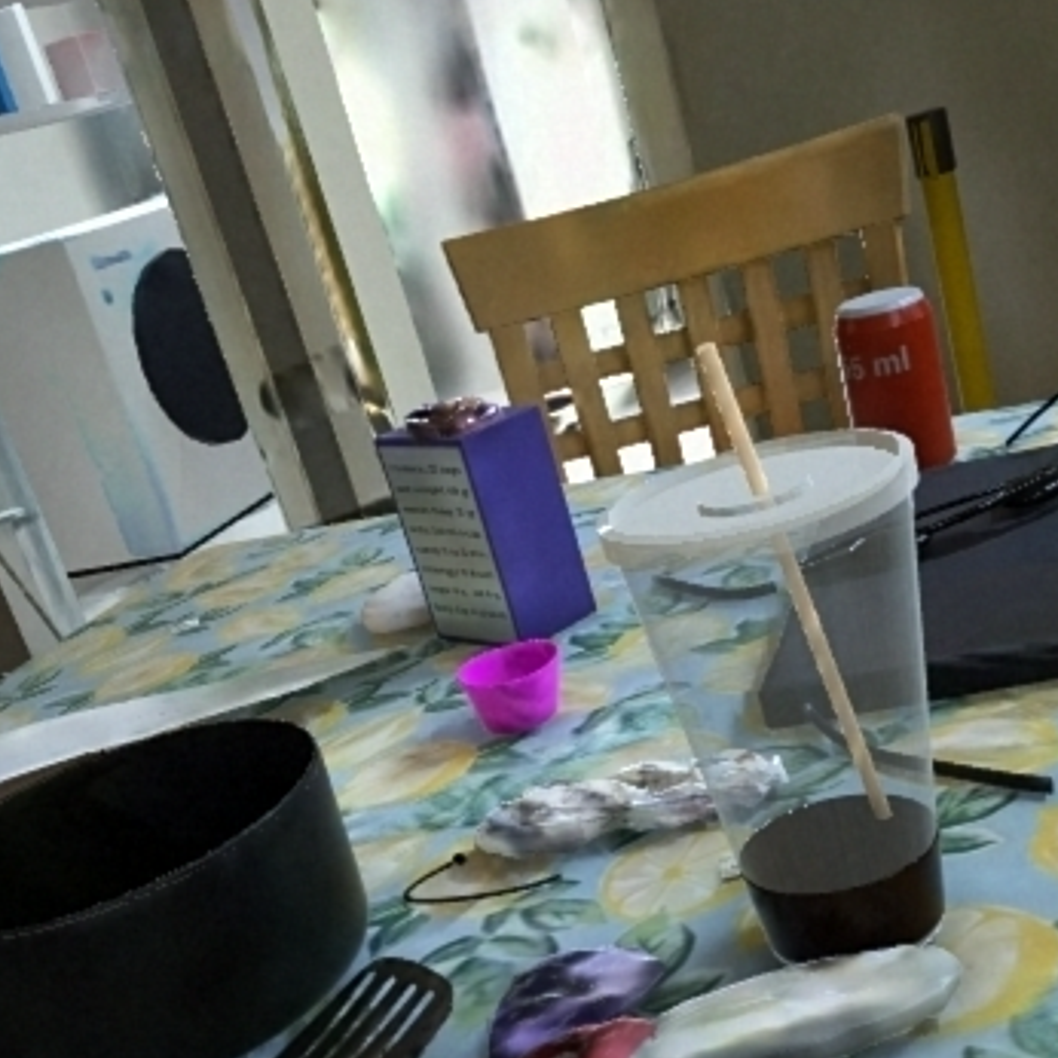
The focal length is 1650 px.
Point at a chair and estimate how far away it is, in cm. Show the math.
Position in the image: (594, 236)
Edges: (502, 375), (904, 261)
Apparent span = √((904 − 502)² + (375 − 261)²) = 418 px
Physical span ≈ 37.3 cm
Distance from the camera = focal length × physical span ÷ apparent span = 1650 × 37.3 ÷ 418 = 147.2 cm
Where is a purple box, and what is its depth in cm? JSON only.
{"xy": [457, 527], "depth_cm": 100.8}
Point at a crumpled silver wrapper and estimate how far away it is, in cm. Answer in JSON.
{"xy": [613, 802], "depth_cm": 73.8}
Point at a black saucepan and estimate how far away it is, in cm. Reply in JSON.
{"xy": [84, 973], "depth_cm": 61.7}
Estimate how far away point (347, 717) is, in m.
1.00
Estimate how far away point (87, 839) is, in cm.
78.0
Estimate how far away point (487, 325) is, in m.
1.51
